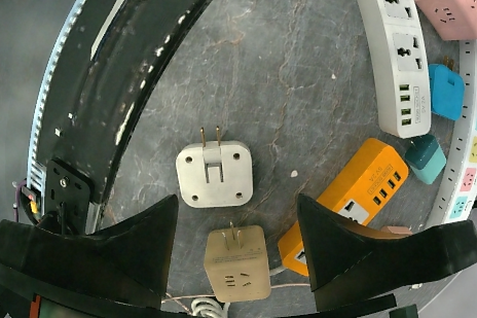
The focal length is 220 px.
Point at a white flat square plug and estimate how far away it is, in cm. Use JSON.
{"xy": [224, 184], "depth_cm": 18.8}
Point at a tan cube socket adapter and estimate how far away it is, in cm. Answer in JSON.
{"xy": [244, 273], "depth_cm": 17.9}
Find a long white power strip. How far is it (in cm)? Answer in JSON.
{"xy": [474, 127], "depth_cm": 15.0}
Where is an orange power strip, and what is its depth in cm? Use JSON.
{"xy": [361, 203], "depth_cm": 18.5}
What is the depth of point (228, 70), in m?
0.161
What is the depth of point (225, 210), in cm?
21.7
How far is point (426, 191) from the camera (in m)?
0.220
